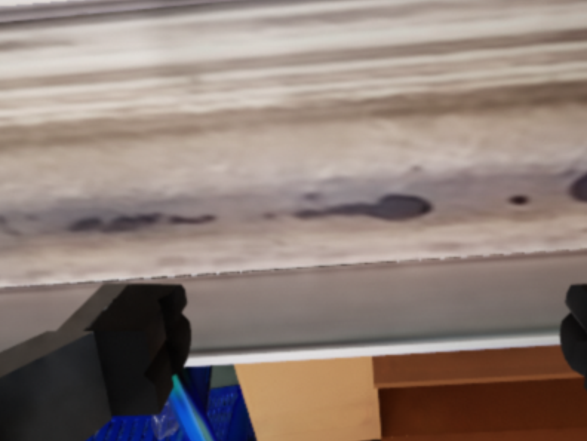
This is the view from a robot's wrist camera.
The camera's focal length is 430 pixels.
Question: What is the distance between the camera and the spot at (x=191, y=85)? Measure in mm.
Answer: 188 millimetres

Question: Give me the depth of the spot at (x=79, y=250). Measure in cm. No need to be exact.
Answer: 25 centimetres

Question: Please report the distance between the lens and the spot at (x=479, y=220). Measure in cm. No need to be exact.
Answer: 21 centimetres

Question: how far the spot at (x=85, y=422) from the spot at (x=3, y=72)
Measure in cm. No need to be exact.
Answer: 17 centimetres

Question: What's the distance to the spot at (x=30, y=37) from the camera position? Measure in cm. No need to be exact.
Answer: 19 centimetres

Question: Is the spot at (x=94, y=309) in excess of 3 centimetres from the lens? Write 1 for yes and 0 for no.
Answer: 1

